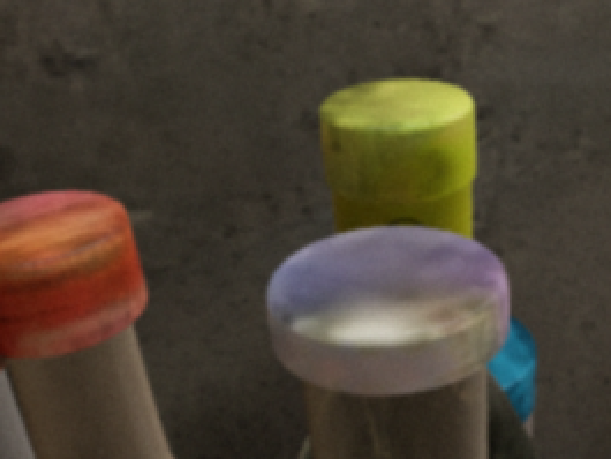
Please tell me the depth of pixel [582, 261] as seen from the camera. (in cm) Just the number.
36.8
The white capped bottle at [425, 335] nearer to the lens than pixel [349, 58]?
Yes.
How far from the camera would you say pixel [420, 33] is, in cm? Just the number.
29.9
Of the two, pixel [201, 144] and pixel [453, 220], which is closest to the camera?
pixel [453, 220]
